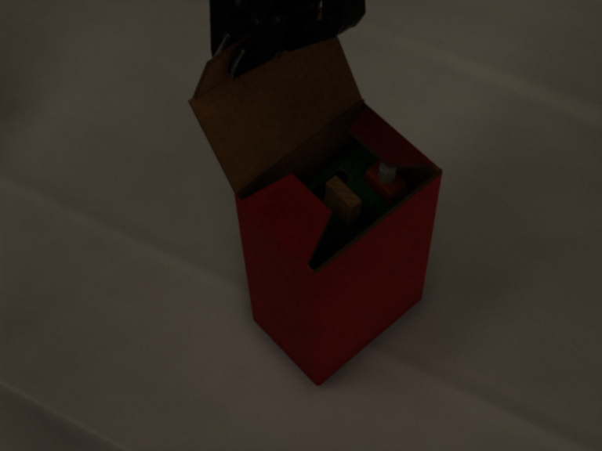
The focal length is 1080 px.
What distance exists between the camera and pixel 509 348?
28.65 inches

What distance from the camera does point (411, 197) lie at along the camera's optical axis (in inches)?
23.54

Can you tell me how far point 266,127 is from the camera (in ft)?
1.96

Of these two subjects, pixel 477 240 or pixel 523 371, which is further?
pixel 477 240

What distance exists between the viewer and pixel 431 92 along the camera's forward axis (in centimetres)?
83.4

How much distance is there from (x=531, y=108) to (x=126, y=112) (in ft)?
1.02

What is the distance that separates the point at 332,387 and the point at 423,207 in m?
0.16

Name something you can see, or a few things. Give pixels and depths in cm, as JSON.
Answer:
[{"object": "box", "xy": [331, 309], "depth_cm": 63.1}, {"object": "bottle", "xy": [378, 182], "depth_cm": 63.2}]

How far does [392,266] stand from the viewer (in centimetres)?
65.5

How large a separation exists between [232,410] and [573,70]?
0.38 m

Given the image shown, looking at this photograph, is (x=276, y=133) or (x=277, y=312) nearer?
(x=276, y=133)

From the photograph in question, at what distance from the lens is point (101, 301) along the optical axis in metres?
0.75

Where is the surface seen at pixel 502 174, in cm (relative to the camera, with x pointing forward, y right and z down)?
(79.6, 14.8, -3.8)

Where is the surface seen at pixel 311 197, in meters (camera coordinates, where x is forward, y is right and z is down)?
(0.582, 0.006, -0.015)

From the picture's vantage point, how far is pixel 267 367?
0.72m

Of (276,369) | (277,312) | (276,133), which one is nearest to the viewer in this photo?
(276,133)

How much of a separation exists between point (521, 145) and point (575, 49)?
103mm

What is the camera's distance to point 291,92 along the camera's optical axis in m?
0.60
